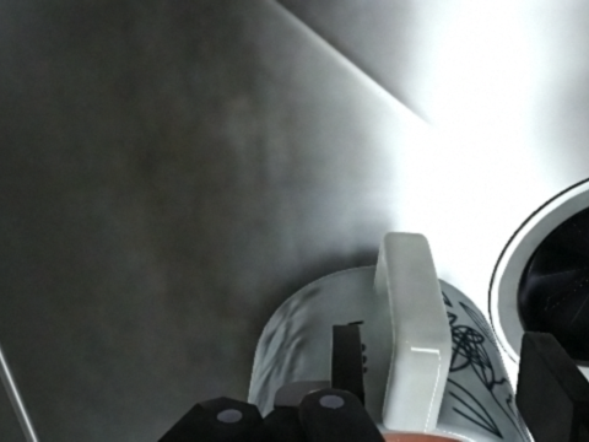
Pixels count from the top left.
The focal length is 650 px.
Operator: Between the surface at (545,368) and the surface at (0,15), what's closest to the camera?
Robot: The surface at (545,368).
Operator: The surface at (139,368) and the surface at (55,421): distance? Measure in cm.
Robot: 5.2 cm.
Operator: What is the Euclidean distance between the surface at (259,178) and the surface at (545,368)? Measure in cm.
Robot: 13.0 cm.
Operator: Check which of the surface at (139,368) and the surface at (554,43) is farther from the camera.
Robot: The surface at (139,368).
